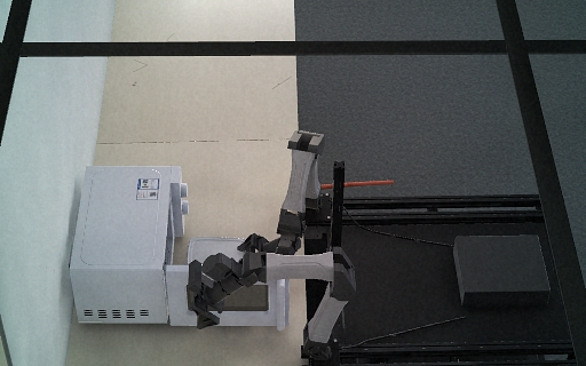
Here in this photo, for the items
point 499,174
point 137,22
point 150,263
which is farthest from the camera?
point 499,174

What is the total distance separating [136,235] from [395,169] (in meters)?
1.90

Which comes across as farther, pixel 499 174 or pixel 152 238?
pixel 499 174

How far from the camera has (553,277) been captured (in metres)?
3.89

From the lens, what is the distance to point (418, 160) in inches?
211.17

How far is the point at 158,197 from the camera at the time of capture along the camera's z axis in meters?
3.77

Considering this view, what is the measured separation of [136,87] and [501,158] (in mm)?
1703

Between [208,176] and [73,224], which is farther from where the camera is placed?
[208,176]

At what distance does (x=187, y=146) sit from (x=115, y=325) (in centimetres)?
80.4

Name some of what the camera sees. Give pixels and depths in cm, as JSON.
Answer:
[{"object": "dark grey box", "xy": [492, 264], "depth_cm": 383.6}, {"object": "white microwave", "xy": [124, 283], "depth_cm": 359.9}]

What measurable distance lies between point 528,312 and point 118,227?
4.115ft

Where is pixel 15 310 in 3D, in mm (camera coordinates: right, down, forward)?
(-648, 298, 2931)

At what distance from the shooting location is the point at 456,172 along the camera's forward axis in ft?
17.44

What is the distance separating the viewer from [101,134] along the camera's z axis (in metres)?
4.35

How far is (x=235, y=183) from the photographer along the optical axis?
13.722 feet

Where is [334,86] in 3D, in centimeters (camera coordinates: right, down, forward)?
(19.0, -44.0, 571.2)

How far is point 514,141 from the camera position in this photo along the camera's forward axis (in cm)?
545.7

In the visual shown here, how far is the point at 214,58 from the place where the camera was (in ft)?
15.27
